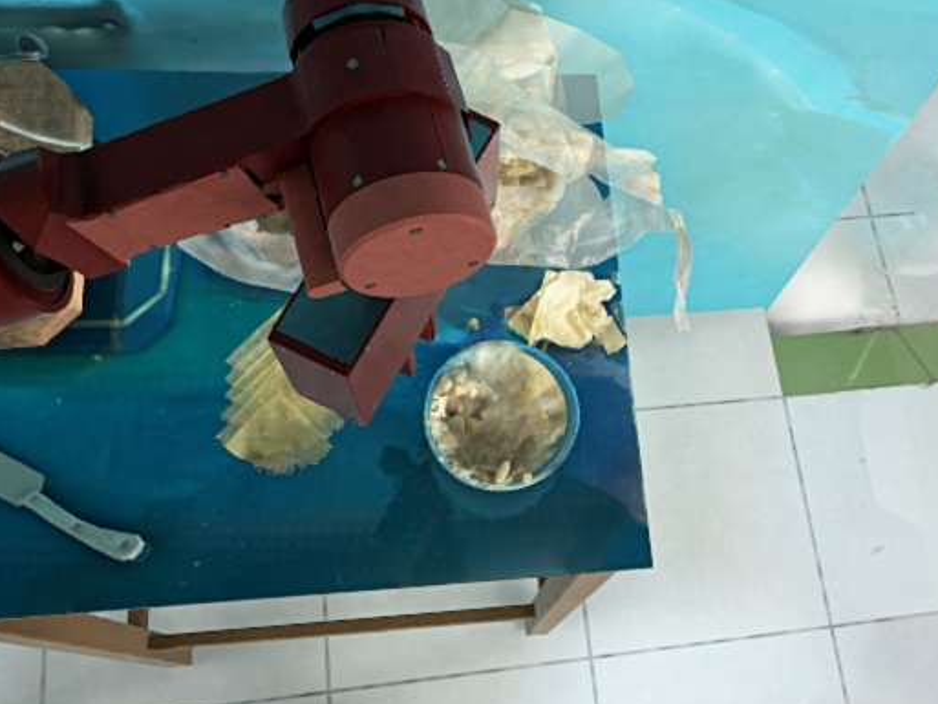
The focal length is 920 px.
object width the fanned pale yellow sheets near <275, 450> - 5.8 cm.
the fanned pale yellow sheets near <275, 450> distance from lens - 72.4 cm.
